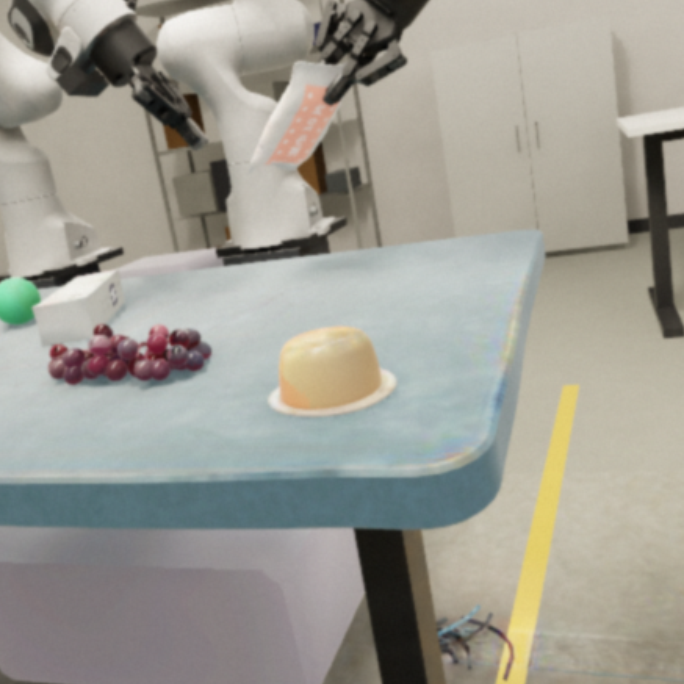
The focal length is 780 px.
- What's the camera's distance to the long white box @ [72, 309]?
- 0.86 meters
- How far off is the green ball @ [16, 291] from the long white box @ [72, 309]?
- 0.18 meters
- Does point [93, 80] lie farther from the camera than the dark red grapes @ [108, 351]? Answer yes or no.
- yes
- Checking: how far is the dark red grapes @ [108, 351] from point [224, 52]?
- 0.70 meters
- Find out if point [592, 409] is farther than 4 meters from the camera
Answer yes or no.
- no
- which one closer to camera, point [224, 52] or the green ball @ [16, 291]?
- the green ball @ [16, 291]
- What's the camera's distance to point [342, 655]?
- 1.45 meters
